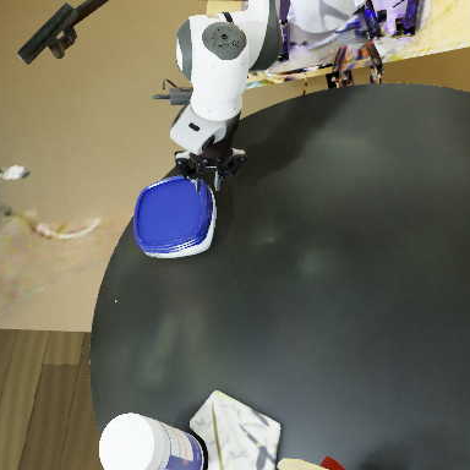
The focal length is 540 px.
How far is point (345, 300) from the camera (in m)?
1.013
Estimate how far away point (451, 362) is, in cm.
89.4
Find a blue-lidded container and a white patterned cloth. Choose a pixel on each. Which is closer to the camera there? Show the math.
Blue-lidded container: pixel (159, 222), depth ≈ 116.4 cm
White patterned cloth: pixel (228, 422), depth ≈ 98.4 cm
Compare the depths: 98.4 < 116.4
Answer: white patterned cloth
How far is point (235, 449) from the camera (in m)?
0.956
